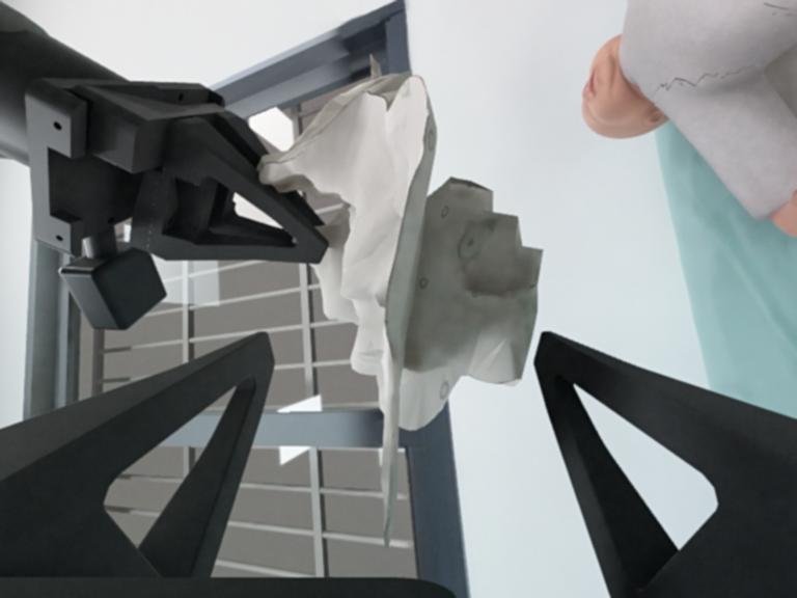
(1) If the hand keeps moving straight where it points, how far until the fingertips are level with the crumpled white cloth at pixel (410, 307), in cm?
Solution: 5.2 centimetres.
(2) What is the remaining forward travel for the fingers to reach pixel (397, 172), in cm?
Solution: 4.9 centimetres.
(3) Tell me the sideways distance I'd have to cover to line up with the crumpled white cloth. In cm, please.
Solution: Right 0.4 centimetres.
(4) Does pixel (31, 71) lie closer than 40 centimetres to the tips of the claw? Answer yes or no.
Solution: Yes.
(5) What's the move from fingertips to pixel (665, 49), per gripper axis, in cm?
Solution: Right 19.5 centimetres; up 10.8 centimetres; forward 21.3 centimetres.
(6) Estimate how far pixel (397, 172) sits to the left or right of the gripper tips. In cm, please.
Solution: Left 0.2 centimetres.
(7) According to the camera on the gripper, do we move up or down to point at pixel (397, 172)?
Solution: Up.
